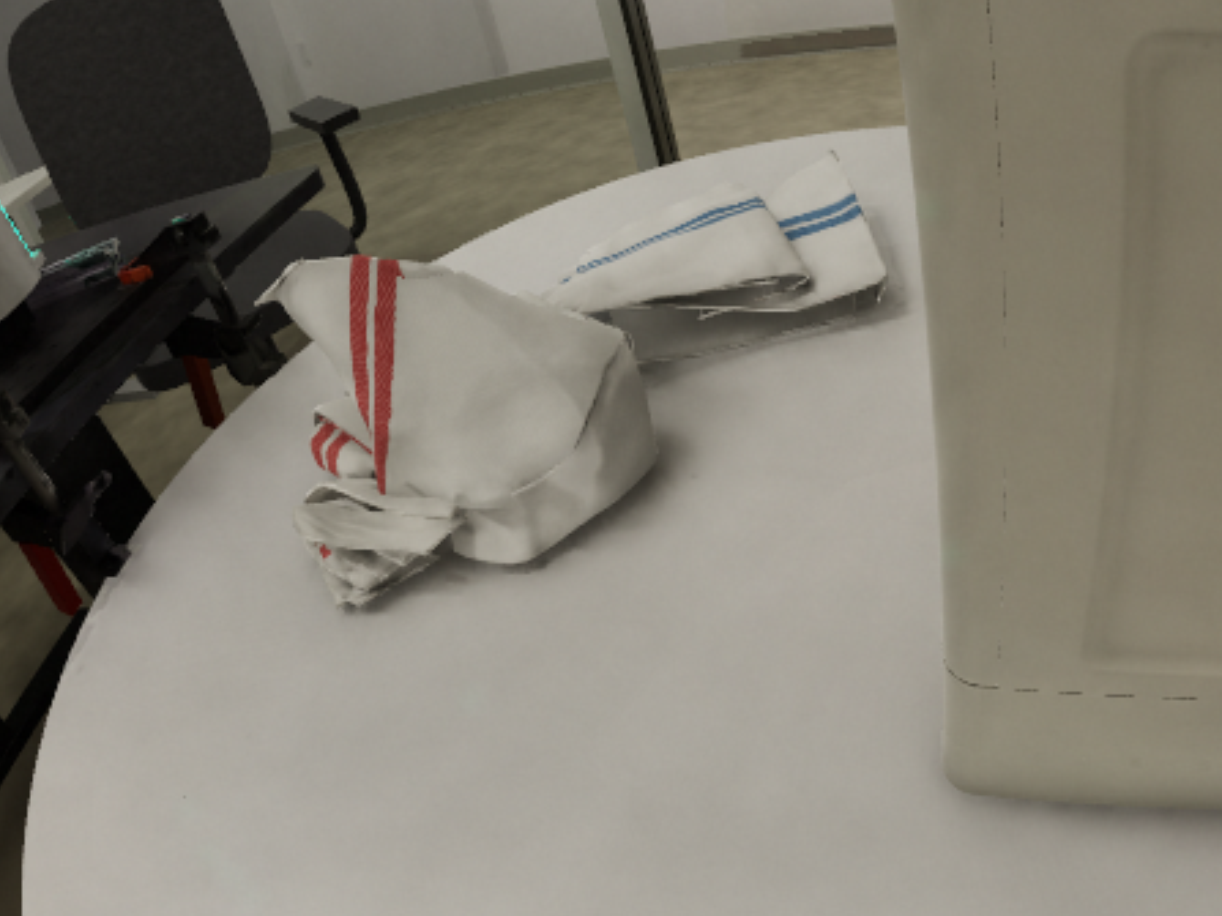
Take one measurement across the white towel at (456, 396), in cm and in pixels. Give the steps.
Physical span ≈ 14.2 cm
Endpoints: (429, 265), (491, 562)
Span in pixels = √((491 - 429)² + (562 - 265)²) = 303 px
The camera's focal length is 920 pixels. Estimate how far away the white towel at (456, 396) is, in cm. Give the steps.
Distance from the camera = focal length · physical span / span in pixels = 920 · 14.2 / 303 = 43.1 cm
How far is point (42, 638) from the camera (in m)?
1.606
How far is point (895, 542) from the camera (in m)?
0.397
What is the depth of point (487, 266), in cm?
69.4
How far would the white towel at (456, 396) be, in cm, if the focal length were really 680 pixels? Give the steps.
Distance from the camera = focal length · physical span / span in pixels = 680 · 14.2 / 303 = 31.9 cm
